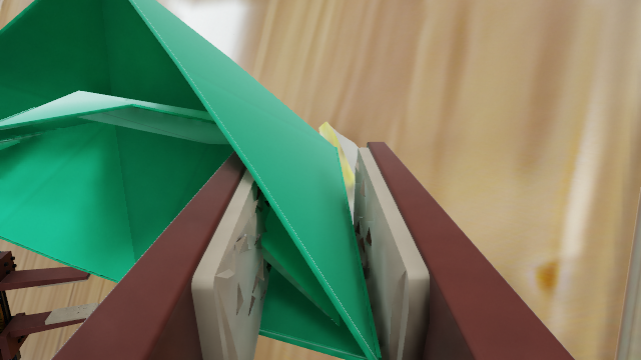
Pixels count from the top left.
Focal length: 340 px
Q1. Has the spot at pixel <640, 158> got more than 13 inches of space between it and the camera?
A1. No

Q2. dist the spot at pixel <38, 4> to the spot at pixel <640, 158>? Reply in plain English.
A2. The distance of the spot at pixel <38, 4> from the spot at pixel <640, 158> is about 329 millimeters.

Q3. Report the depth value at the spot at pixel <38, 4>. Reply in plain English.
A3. Along the camera's viewing axis, the spot at pixel <38, 4> is 91 millimeters out.

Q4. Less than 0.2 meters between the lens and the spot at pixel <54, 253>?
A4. Yes

